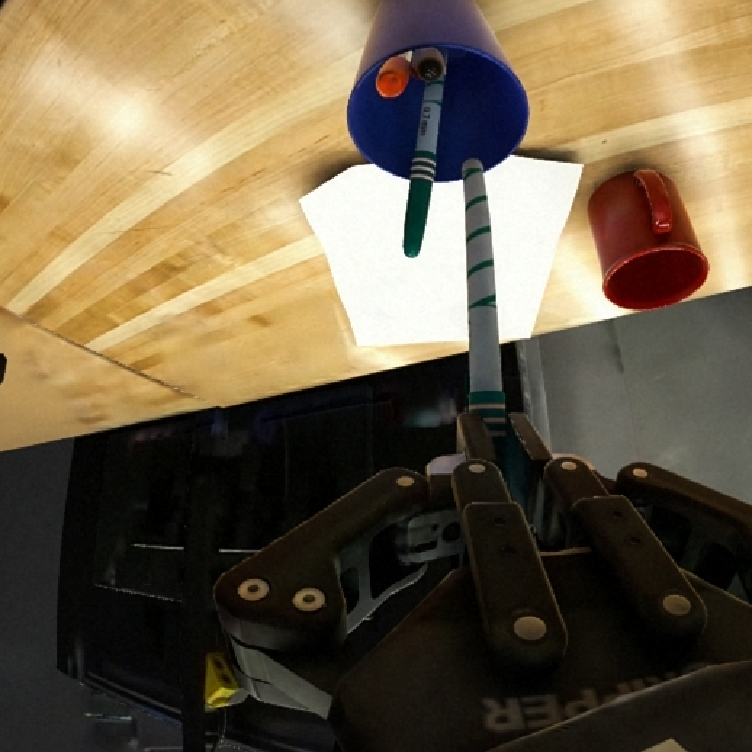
**So if I just push forward from here, do I pass within 5cm of the green striped marker at (481, 231)?**
No

**Gripper-to-red mug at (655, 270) alignment offset, please. Measure in cm.**
Right 18.7cm / up 3.8cm

**Project the fingertip-to-green striped marker at (481, 231) vector onto the approach axis: how long is it in cm?**
2.8cm

**Along the approach direction, how far is the red mug past the fingertips in cm?**
23.1cm

